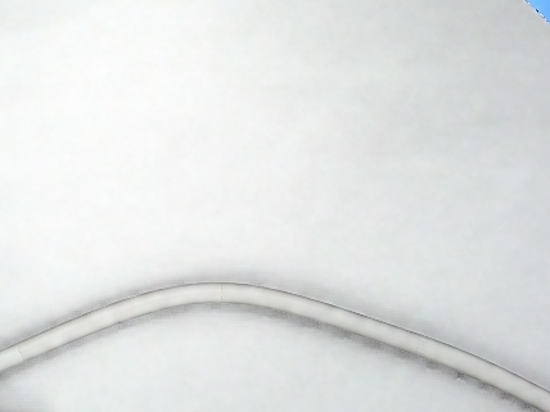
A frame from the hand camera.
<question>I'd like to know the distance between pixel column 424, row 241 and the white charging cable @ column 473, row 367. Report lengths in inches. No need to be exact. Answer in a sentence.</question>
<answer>I'd say 1 in.</answer>
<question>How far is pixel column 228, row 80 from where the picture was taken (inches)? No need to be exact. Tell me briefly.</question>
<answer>Estimated at 9 in.</answer>
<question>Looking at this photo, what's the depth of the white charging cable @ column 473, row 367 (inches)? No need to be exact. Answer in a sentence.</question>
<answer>It's about 9 in away.</answer>
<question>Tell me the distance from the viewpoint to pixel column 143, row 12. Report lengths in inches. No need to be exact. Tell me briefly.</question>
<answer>Somewhere near 9 in.</answer>
